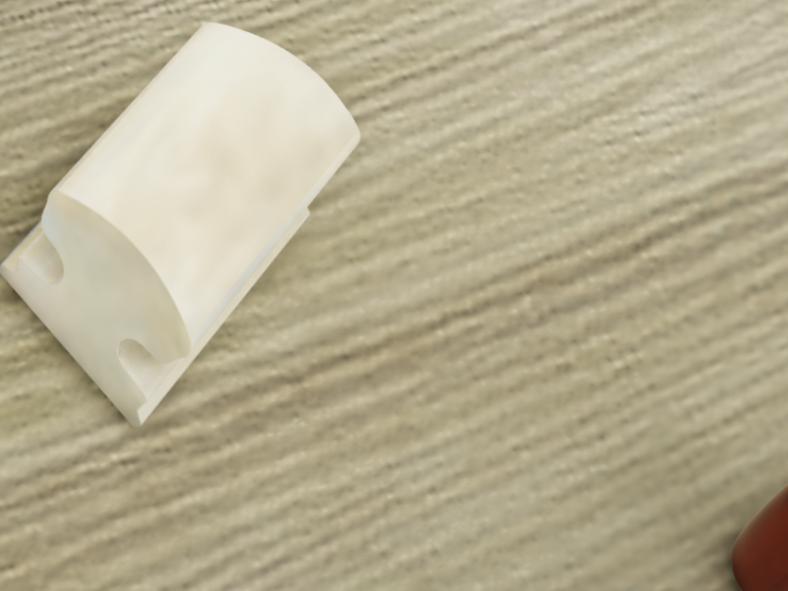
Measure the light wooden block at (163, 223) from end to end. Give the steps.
Real span ≈ 5.8 cm
Opposite edges: (65, 347), (296, 57)
Span in the image = √((296 − 65)² + (347 − 57)²) = 371 px
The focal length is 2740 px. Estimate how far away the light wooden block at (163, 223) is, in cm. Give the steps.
Distance from the camera = focal length × real span ÷ span in the image = 2740 × 5.8 ÷ 371 = 42.8 cm
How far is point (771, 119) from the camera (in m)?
0.513
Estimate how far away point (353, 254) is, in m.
0.456
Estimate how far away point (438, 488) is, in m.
0.438
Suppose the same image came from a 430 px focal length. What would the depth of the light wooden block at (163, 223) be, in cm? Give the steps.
Distance from the camera = focal length × real span ÷ span in the image = 430 × 5.8 ÷ 371 = 6.7 cm
